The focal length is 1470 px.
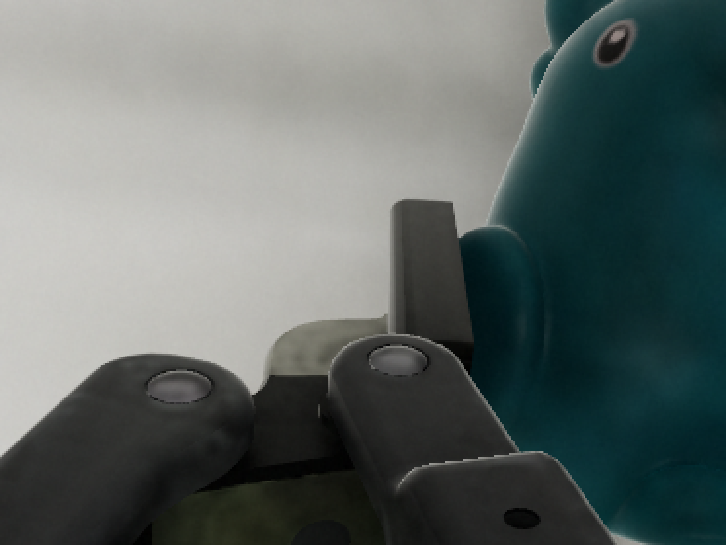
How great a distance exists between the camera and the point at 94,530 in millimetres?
101

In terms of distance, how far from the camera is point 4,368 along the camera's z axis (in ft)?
0.86

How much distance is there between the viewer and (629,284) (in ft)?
0.50

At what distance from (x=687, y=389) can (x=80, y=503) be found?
72 millimetres

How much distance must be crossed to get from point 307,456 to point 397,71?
11.1 cm

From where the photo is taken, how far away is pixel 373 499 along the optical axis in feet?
0.36

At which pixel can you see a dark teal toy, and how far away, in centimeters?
[619, 293], 15.3 centimeters

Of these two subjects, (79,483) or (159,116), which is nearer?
(79,483)

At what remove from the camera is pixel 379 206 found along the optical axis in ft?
0.75

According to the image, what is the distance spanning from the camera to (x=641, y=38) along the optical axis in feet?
0.52

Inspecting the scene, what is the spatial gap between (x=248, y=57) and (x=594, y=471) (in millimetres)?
100

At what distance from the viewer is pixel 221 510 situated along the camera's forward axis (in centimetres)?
11.7

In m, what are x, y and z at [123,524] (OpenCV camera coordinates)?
(-0.017, 0.018, 0.104)

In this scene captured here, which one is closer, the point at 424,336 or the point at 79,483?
the point at 79,483

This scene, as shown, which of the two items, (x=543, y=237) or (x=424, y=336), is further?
(x=543, y=237)

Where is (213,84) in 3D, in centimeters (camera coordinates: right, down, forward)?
(-2.3, -2.9, 23.0)

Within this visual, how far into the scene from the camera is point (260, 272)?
23.9 centimetres

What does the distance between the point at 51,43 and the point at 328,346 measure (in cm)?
11.8
